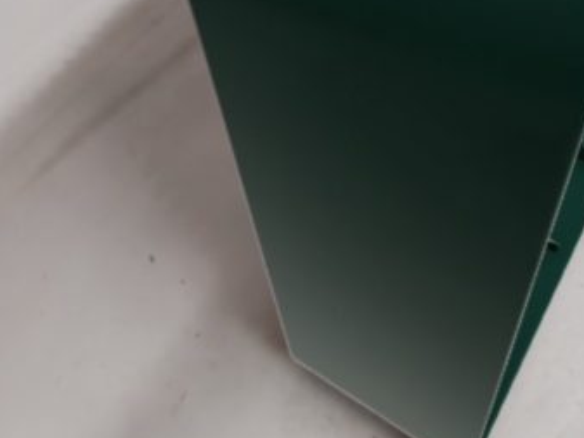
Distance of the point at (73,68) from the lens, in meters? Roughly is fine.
0.42

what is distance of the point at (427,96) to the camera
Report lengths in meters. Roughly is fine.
0.12

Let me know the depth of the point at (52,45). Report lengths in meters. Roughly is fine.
0.43

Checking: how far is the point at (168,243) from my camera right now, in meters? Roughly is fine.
0.34

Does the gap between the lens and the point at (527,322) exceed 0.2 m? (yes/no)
yes

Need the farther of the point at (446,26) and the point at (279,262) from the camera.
point at (279,262)

